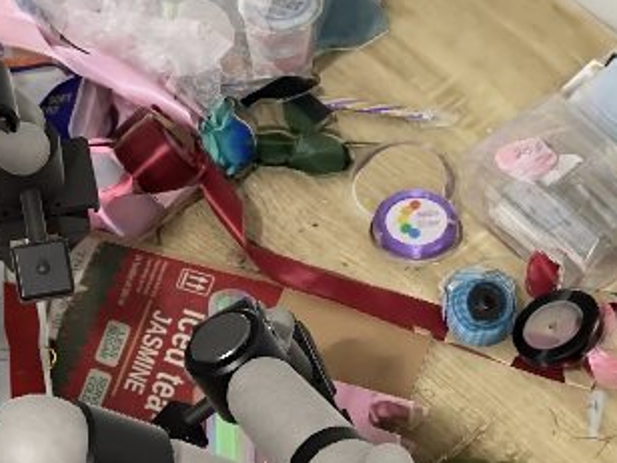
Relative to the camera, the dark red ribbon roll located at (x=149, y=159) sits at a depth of 3.35m.
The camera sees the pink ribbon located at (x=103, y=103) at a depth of 3.43m.
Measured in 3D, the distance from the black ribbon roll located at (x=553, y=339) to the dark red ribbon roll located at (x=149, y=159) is 0.35m.
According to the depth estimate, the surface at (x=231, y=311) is 2.97m from the camera.
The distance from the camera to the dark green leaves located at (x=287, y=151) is 3.43m.
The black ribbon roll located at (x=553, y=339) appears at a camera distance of 3.28m.
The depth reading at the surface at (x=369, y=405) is 3.23m.
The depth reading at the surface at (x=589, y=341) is 3.27m.
